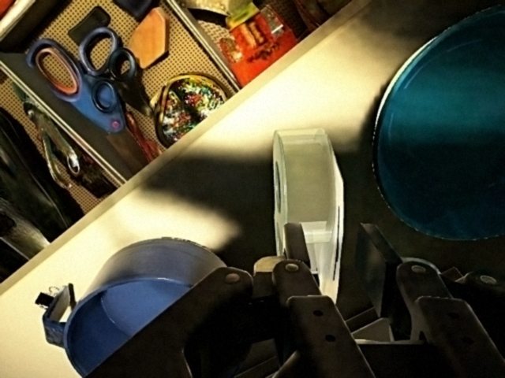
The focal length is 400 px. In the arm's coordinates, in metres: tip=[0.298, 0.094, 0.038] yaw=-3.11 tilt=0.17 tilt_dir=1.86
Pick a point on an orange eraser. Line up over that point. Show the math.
Orange eraser: pixel (151, 48)
Spot straight below the gripper: (317, 217)
Gap right in the picture ≈ -0.118 m
Gap up in the picture ≈ 0.045 m
Picture right, in the arm's axes = (cos(yaw), sin(yaw)) = (cos(-3.11), sin(-3.11)) = (-1.000, -0.032)
Picture up, in the arm's axes = (-sin(yaw), cos(yaw)) = (0.032, -1.000)
Move = gap right * picture right + gap up * picture up = -0.118 * (-1.000, -0.032) + 0.045 * (0.032, -1.000) = (0.119, -0.041) m
New position = tip + move = (0.298, 0.094) + (0.119, -0.041) = (0.417, 0.053) m
Length of the move = sqrt(0.119^2 + (-0.041)^2) = 0.126 m
Lined up before moving (within 0.02 m)? 0.126 >= 0.02, so no
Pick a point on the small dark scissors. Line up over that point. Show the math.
Small dark scissors: pixel (123, 85)
Spot straight below the gripper: (317, 217)
Gap right in the picture ≈ -0.146 m
Gap up in the picture ≈ 0.013 m
Picture right, in the arm's axes = (cos(yaw), sin(yaw)) = (cos(-3.11), sin(-3.11)) = (-1.000, -0.032)
Picture up, in the arm's axes = (-sin(yaw), cos(yaw)) = (0.032, -1.000)
Move = gap right * picture right + gap up * picture up = -0.146 * (-1.000, -0.032) + 0.013 * (0.032, -1.000) = (0.146, -0.008) m
New position = tip + move = (0.298, 0.094) + (0.146, -0.008) = (0.444, 0.086) m
Length of the move = sqrt(0.146^2 + (-0.008)^2) = 0.146 m
Lined up before moving (within 0.02 m)? 0.146 >= 0.02, so no
